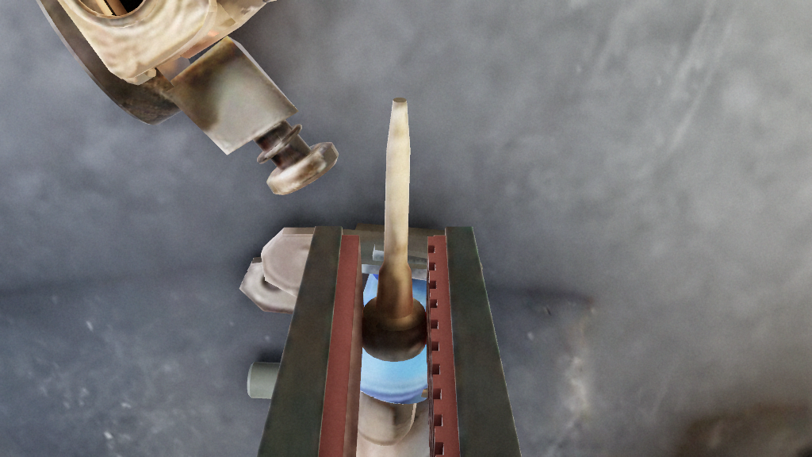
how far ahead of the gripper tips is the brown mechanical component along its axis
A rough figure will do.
roughly 0.05 m
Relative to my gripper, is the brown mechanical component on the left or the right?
left
